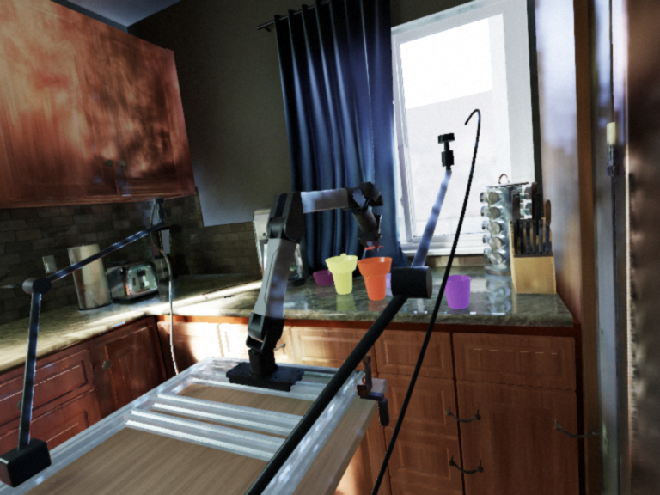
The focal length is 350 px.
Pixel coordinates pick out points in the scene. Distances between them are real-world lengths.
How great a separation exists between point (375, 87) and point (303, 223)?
90.3cm

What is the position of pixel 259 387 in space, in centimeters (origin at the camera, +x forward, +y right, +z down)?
(85.9, -17.1, 34.1)

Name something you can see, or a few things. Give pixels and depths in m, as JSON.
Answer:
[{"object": "purple cup", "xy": [458, 296], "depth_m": 0.989}, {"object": "toaster", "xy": [142, 278], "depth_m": 1.659}, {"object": "yellow bowl", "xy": [346, 265], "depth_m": 1.258}, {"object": "orange cup", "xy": [377, 290], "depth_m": 1.169}, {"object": "wooden knife block", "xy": [532, 249], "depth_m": 1.066}]

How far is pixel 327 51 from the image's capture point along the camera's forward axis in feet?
5.131

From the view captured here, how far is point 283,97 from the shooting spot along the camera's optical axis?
5.639 ft

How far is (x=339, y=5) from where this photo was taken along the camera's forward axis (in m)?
1.533

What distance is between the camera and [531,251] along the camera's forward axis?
1.063 metres

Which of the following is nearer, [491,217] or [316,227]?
[491,217]

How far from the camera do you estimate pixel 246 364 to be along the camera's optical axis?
0.938m

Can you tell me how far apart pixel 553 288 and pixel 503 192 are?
41.2 cm

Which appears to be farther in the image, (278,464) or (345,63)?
(345,63)

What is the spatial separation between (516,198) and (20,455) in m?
1.243

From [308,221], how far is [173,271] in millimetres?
948

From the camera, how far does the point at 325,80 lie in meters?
1.607

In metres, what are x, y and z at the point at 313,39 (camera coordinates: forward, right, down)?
(1.590, -0.076, -0.937)

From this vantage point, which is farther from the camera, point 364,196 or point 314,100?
point 314,100

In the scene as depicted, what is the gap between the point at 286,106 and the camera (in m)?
1.694

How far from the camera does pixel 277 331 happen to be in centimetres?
86.2
